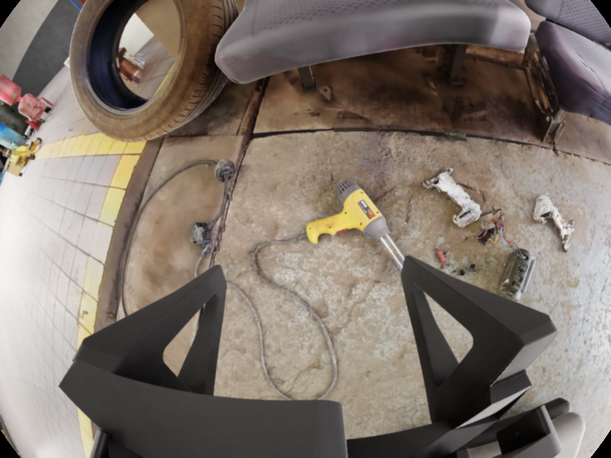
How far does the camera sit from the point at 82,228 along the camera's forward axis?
0.839 metres

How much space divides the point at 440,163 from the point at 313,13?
46.7 cm

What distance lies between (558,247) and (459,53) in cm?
60.2

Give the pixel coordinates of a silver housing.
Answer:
(465, 216)

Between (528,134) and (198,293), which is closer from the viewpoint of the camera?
(198,293)

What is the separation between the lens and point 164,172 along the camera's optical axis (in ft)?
2.595

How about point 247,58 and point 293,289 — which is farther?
point 293,289

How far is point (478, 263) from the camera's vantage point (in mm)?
494

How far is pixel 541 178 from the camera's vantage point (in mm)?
484

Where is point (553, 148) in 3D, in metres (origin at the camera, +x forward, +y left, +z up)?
(0.491, -0.786, 0.256)

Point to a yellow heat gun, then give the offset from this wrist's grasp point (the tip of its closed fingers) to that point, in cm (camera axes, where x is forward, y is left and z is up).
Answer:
(377, 229), offset (40.7, -15.1, 1.8)

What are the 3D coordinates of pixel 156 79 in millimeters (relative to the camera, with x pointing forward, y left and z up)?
(965, 760, 763)

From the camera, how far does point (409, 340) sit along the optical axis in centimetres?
49.4

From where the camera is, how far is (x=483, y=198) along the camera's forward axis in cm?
52.5

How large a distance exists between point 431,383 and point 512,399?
0.038m

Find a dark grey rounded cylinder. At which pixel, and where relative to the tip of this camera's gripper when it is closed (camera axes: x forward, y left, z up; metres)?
(229, 164), offset (0.536, 0.213, 0.196)

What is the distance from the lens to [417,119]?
0.621 m

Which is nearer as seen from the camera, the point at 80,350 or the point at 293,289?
the point at 80,350

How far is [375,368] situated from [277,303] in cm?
28.1

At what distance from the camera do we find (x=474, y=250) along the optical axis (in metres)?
0.504
